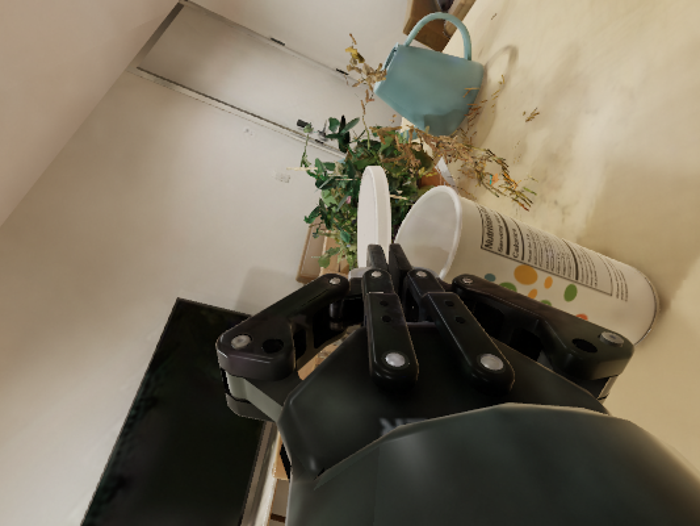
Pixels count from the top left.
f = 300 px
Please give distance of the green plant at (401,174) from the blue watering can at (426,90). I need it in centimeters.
approximately 28.6 cm
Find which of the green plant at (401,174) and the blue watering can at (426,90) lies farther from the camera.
the blue watering can
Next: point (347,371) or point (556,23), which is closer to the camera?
point (347,371)
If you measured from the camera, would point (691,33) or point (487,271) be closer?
point (487,271)
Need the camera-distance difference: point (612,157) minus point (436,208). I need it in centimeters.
approximately 4.6 cm
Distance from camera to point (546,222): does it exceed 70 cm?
no
